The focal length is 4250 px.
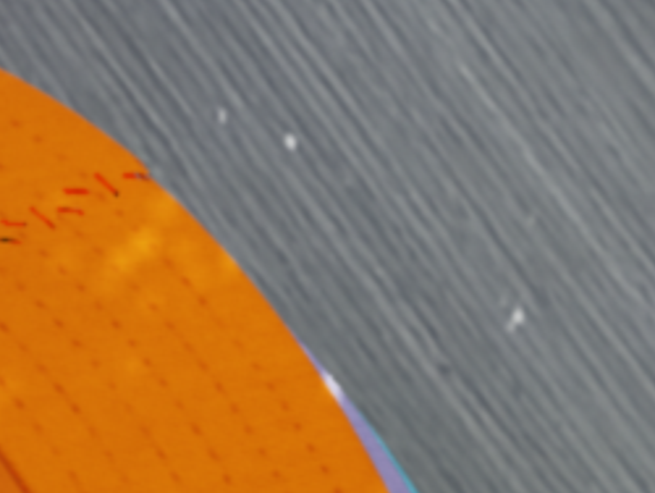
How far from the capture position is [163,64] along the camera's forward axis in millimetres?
642

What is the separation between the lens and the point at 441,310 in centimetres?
62.1

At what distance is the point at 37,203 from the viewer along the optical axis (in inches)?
18.11

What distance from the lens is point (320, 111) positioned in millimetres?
633

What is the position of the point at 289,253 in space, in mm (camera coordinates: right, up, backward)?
(-6, -1, -630)

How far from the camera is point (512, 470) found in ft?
2.009

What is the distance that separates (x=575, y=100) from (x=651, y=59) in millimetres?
13

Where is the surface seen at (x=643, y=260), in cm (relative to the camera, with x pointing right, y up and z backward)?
(4.6, -0.2, -61.3)

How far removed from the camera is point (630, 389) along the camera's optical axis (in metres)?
0.609

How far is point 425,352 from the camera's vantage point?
2.034 feet

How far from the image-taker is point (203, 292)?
46.1 centimetres

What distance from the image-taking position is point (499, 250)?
0.620 meters

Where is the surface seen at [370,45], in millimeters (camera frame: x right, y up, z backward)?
(6, 30, -633)

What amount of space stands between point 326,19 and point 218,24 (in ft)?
0.056

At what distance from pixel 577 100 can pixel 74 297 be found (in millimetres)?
184

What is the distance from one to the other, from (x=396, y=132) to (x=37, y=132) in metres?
0.164
